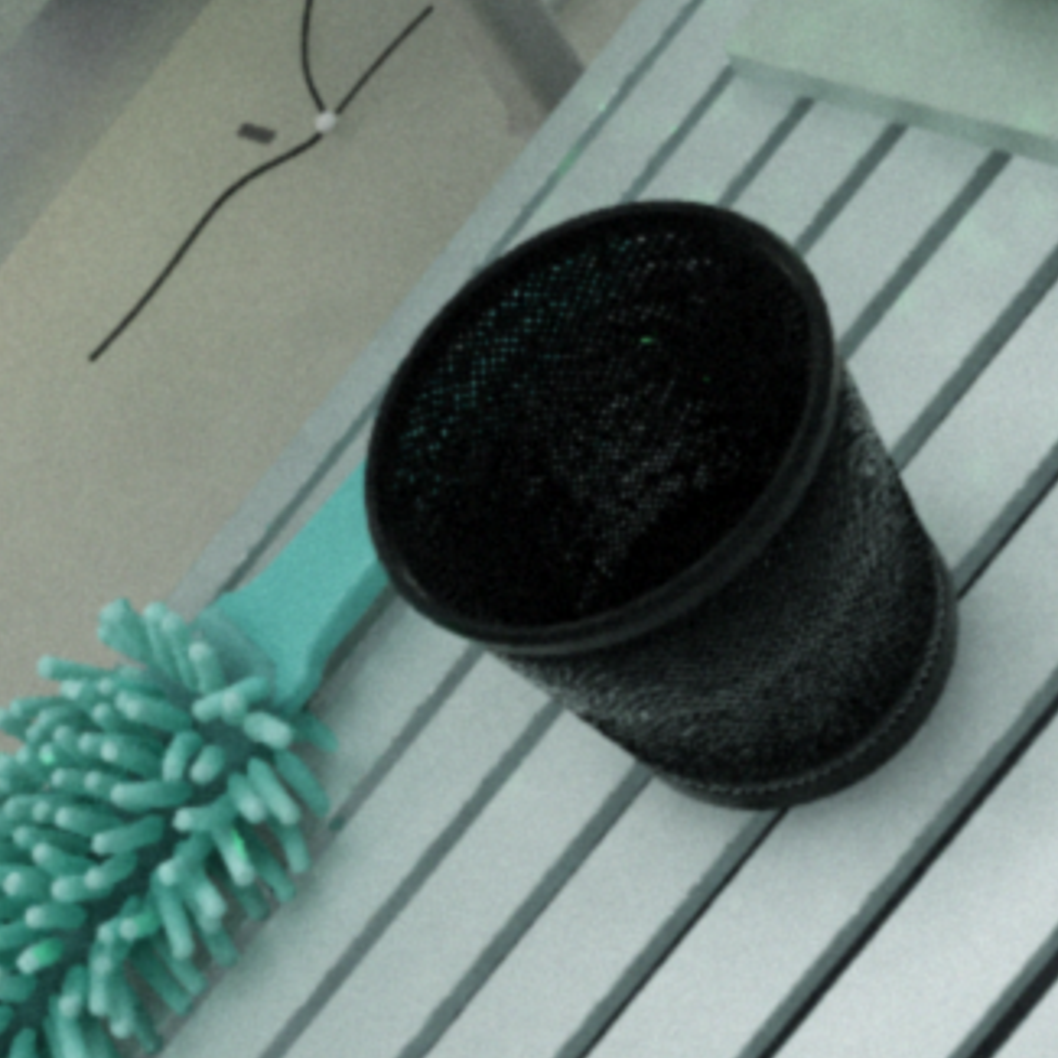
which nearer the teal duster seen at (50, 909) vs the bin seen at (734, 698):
The bin
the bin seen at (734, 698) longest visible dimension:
12 cm
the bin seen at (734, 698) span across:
8 cm
